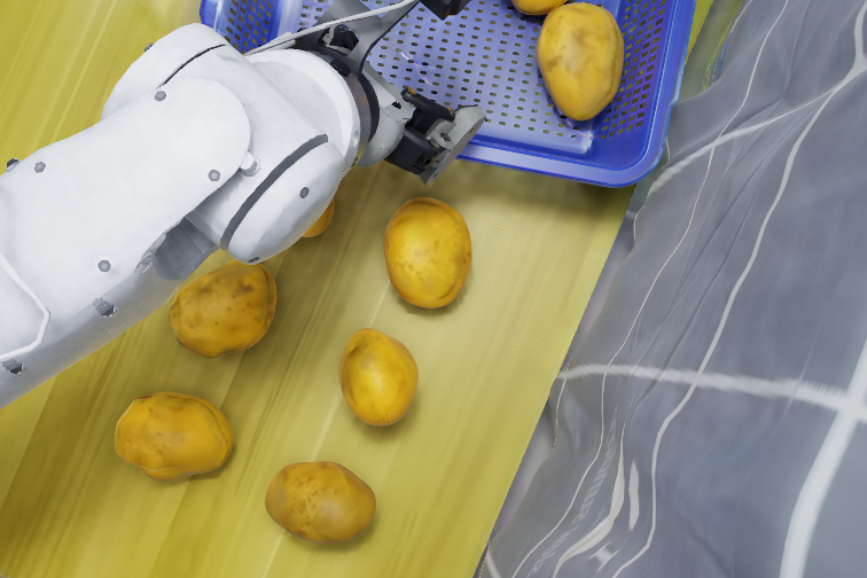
Query: The yellow brown potato at (322,492) — how wide is it in reality, in m?
Result: 0.083
Query: I need the width of the yellow potato at (415,235). Give it in m.
Result: 0.068
Query: If I'm looking through this camera, how far away is the yellow brown potato at (322,492), in m?
Result: 0.728
